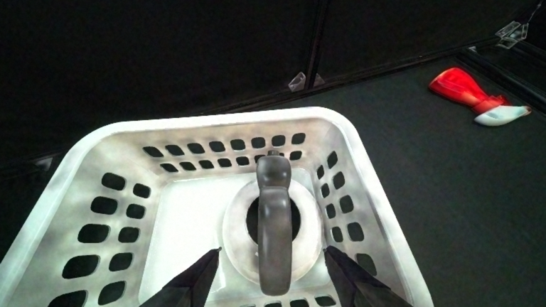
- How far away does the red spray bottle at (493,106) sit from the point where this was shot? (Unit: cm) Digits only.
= 29.3
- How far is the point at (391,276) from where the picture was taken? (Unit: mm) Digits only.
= 113
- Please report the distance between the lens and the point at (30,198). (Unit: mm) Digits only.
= 239
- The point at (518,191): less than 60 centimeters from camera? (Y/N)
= Y
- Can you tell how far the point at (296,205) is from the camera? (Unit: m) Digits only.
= 0.163
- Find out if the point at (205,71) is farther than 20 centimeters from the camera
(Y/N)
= Y
